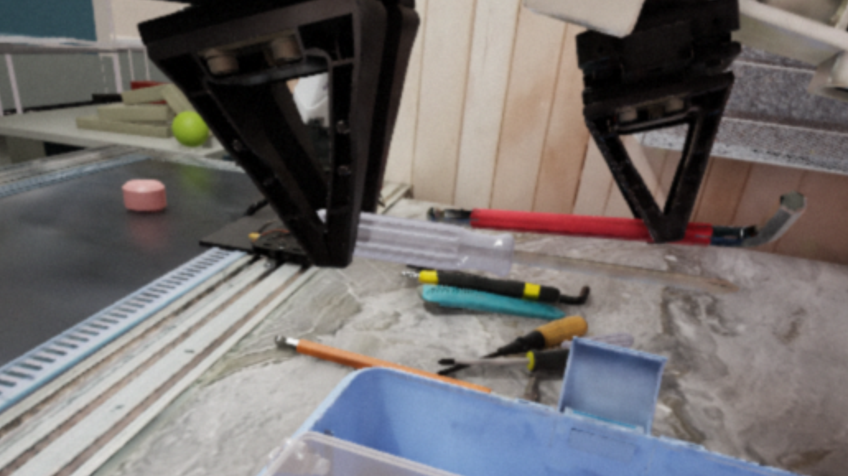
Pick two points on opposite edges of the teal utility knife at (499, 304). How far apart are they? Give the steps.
Real size ≈ 14.7 cm
Edges: (416, 293), (566, 314)
Size in the image = √((566 − 416)² + (314 − 293)²) = 151 px
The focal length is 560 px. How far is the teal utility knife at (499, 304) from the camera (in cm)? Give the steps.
Distance from the camera = focal length × real size / size in the image = 560 × 14.7 / 151 = 54.5 cm
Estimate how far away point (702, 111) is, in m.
0.261
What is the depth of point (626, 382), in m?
0.302
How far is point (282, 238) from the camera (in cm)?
64.7
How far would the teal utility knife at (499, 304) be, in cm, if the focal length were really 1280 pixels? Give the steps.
Distance from the camera = focal length × real size / size in the image = 1280 × 14.7 / 151 = 124.6 cm
